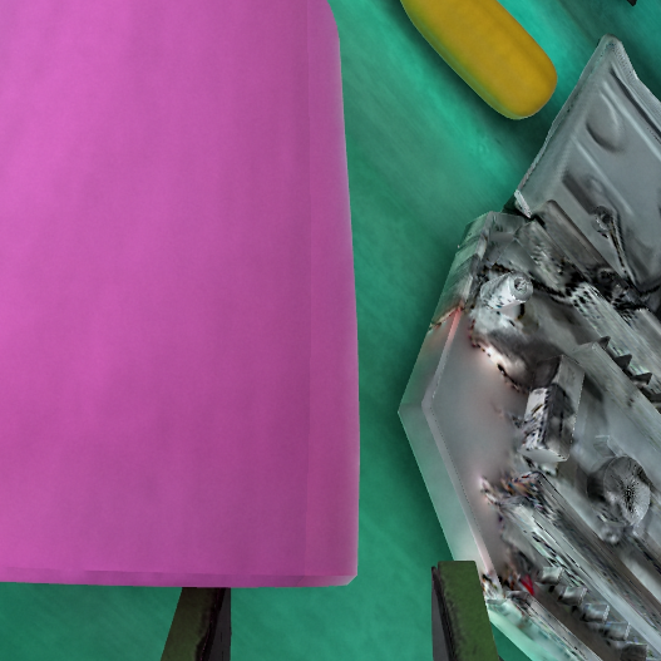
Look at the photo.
find the forward offset of the yellow handled screwdriver at (507,85) from the fingertips along the gripper's pointing direction
18.9 centimeters.
In this wrist-cam shot, is the yellow handled screwdriver at (507,85) on the left or the right side of the fingers?
Right.
does point (469,309) fall within 30 centimeters of gripper tips
Return a boolean.
True
Should the gripper go up or down in the onboard camera view so it's aimed squarely at the yellow handled screwdriver at (507,85)?
Up.
Point (528,365), relative to the gripper: left side or right side?
Right.
Would a 5 centimeters advance of the TCP along its approach vector fall short of point (528,365)? Return a boolean.
True
